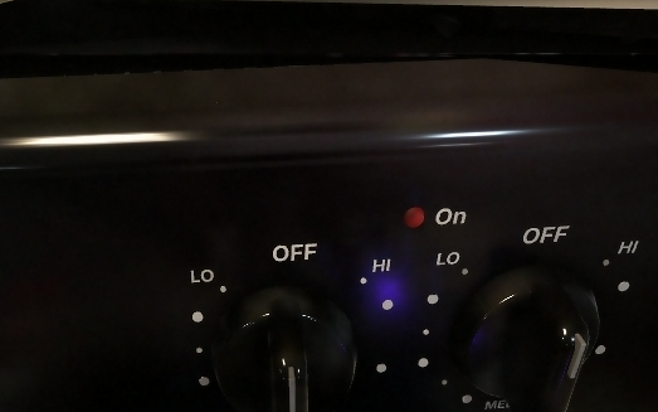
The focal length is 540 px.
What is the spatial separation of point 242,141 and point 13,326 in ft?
0.290

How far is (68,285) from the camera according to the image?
15.2 cm

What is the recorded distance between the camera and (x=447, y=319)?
0.565 feet

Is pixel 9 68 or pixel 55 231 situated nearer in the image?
pixel 9 68

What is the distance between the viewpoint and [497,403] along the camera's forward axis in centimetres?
19.0

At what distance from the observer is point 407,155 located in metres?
0.148

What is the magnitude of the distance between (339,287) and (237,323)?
0.105 ft

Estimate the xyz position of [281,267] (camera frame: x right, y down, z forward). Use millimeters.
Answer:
(-14, 18, 158)

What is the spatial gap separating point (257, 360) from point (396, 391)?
0.177 ft

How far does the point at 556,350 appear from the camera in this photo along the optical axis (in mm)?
149

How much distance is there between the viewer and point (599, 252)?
0.168m

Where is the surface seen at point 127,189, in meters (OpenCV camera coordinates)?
(-0.054, -0.004, 0.142)

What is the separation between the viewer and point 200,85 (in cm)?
15.6

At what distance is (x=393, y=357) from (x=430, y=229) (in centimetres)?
4.7

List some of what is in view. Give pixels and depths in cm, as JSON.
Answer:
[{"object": "stove knob", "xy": [293, 368], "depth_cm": 13.7}]

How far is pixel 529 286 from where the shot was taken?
0.162 meters

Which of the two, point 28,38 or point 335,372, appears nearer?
point 28,38

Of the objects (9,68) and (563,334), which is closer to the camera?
(9,68)
